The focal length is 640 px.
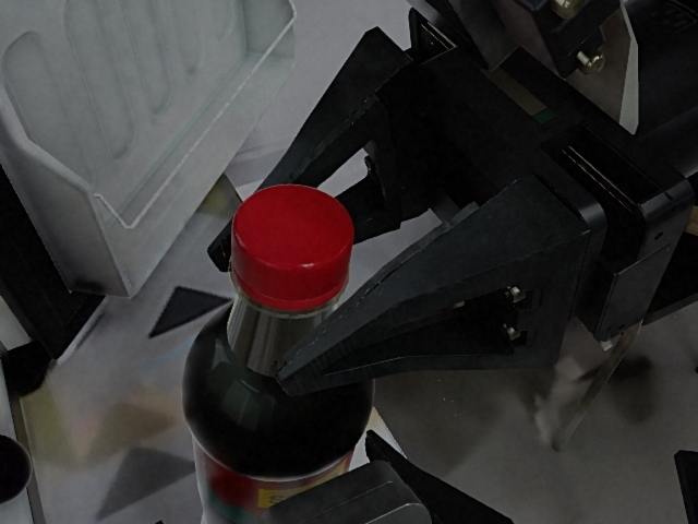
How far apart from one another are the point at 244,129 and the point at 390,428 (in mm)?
878

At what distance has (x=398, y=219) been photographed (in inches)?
8.75

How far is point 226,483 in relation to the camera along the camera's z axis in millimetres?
212

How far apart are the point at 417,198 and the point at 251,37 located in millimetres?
512

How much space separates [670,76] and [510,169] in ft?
0.176

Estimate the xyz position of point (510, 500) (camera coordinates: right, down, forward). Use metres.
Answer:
(0.315, 0.464, 1.249)

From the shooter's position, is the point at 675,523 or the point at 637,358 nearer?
the point at 675,523

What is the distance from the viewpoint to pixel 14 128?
37.8 cm

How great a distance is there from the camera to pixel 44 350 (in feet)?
1.717

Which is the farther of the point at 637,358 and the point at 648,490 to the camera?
the point at 637,358

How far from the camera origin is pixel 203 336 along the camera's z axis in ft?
0.659

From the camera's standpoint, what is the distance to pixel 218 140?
0.607m

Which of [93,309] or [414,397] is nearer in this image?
[93,309]

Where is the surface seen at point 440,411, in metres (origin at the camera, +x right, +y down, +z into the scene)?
(0.193, 0.315, 1.360)

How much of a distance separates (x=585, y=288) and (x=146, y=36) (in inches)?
18.07

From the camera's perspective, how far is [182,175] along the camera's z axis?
577mm

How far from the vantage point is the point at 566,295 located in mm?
158

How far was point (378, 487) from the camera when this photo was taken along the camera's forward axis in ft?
0.555

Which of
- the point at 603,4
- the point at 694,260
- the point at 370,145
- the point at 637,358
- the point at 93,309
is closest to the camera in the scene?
the point at 603,4

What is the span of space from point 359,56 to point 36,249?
0.354m

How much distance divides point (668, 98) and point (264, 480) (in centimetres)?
15.9

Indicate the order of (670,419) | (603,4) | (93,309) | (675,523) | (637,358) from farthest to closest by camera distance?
(637,358), (670,419), (675,523), (93,309), (603,4)

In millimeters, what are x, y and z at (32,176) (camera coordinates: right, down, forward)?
(-199, -54, 403)
